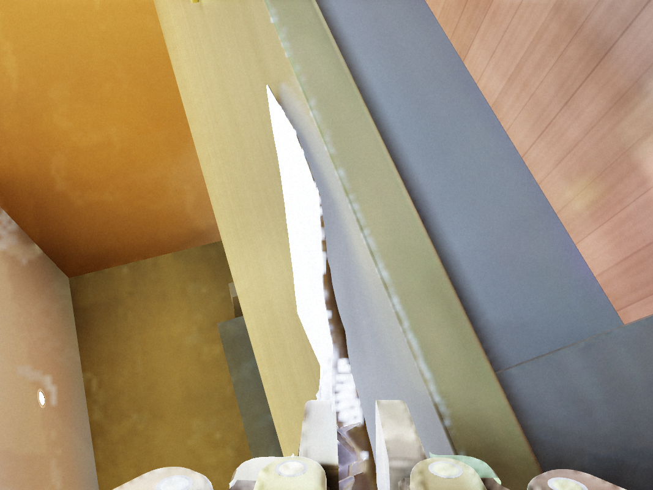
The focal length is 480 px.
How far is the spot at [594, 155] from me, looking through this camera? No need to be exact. 98 centimetres
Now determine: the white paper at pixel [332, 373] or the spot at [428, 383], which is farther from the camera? the spot at [428, 383]
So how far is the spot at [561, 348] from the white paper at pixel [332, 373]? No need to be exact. 11 centimetres
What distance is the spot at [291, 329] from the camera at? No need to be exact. 42 centimetres
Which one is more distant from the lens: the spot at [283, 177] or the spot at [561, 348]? the spot at [283, 177]
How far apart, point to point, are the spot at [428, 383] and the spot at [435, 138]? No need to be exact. 12 centimetres
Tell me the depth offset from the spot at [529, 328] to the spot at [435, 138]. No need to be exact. 4 centimetres
